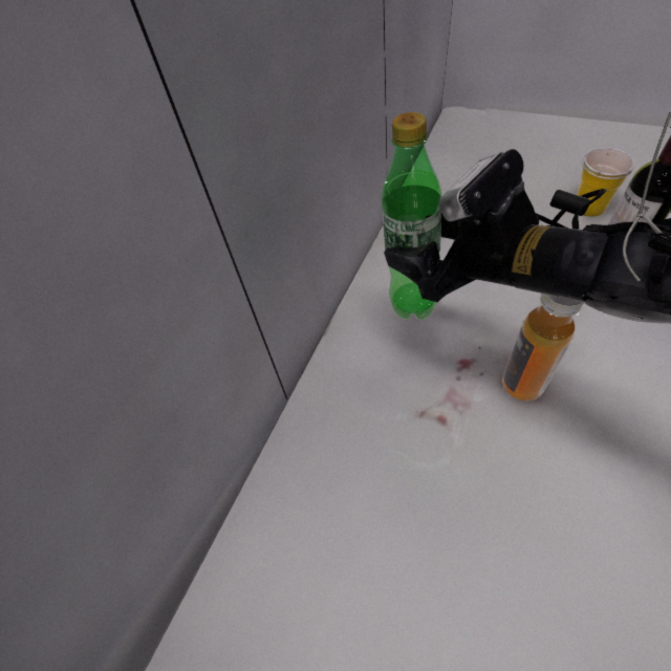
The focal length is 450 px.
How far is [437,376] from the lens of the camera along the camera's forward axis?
61.5 cm

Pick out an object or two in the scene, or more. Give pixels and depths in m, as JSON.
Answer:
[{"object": "cup", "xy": [607, 160], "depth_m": 0.733}, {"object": "orange juice bottle", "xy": [534, 365], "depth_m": 0.509}, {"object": "green soda bottle", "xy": [411, 185], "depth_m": 0.420}]

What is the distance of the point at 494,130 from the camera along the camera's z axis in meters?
0.941

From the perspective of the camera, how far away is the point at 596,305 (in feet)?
1.131

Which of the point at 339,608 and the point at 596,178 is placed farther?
the point at 596,178

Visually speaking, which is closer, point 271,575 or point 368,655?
point 368,655

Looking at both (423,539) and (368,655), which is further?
(423,539)

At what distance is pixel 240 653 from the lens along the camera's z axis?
1.492 ft

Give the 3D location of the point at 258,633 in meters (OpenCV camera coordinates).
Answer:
(-0.080, 0.308, 0.463)

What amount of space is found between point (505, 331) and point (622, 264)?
32.7 cm

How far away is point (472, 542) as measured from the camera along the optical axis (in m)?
0.491

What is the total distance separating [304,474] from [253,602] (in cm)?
14.5

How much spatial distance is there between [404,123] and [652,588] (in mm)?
512

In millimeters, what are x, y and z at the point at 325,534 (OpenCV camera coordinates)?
(-11, 227, 512)

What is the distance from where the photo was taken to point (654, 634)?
0.428 metres

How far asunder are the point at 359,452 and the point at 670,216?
25.69 inches

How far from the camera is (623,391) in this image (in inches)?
22.59

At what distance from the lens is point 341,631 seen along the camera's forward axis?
456mm
